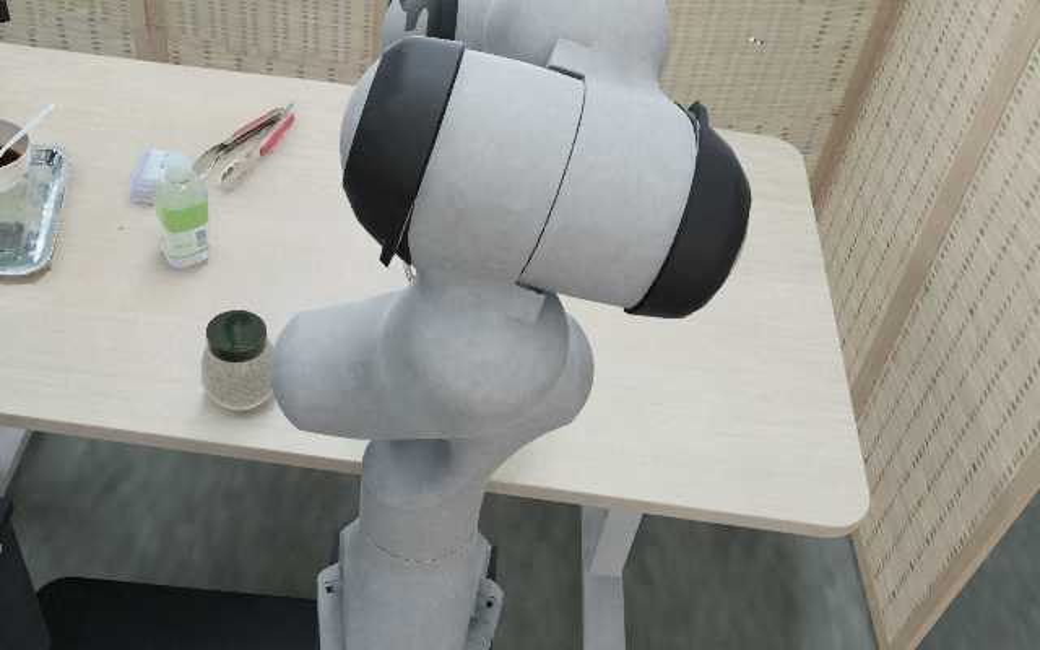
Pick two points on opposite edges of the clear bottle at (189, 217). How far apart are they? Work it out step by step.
Real span ≈ 6.6 cm
Opposite edges: (156, 221), (209, 216)
Apparent span = √((209 − 156)² + (221 − 216)²) = 53 px
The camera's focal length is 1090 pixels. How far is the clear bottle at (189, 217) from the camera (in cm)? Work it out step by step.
Depth = focal length × real span / apparent span = 1090 × 6.6 / 53 = 135.7 cm
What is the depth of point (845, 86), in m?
2.21
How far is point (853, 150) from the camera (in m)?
2.24
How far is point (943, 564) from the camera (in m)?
1.72
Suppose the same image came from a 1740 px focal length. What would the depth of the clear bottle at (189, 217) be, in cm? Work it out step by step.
Depth = focal length × real span / apparent span = 1740 × 6.6 / 53 = 216.7 cm
